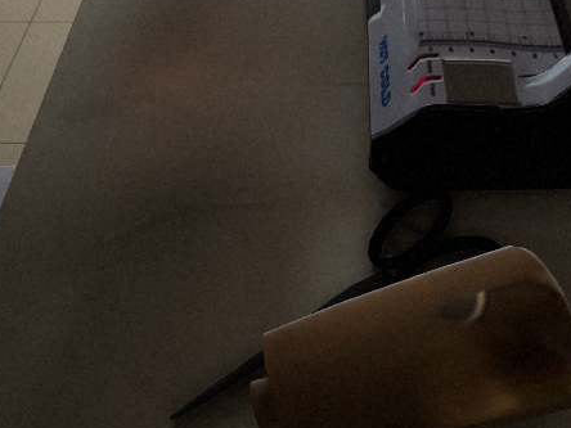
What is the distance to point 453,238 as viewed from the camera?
0.264m

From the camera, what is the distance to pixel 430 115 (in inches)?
9.42

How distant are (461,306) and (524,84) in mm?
122

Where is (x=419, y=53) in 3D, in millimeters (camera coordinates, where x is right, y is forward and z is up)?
(67, 258, 78)

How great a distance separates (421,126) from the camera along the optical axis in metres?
0.246

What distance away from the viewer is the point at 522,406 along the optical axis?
0.177 metres

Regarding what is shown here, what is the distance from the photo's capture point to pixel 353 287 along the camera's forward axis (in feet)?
0.852

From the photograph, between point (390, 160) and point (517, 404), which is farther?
point (390, 160)

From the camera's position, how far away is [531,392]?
0.174 m

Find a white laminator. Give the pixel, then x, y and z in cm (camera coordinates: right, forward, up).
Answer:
(517, 76), at (11.1, 24.2, 6.5)

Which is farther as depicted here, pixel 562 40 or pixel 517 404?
pixel 562 40

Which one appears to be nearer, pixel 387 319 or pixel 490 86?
pixel 387 319

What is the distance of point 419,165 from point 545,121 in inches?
2.51

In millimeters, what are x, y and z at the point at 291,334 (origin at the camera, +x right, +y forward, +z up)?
(4, 199, -46)

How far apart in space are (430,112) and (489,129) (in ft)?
0.102

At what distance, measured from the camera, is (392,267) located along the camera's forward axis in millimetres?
261

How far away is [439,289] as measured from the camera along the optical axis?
0.628ft

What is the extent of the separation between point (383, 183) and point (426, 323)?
11.6 centimetres
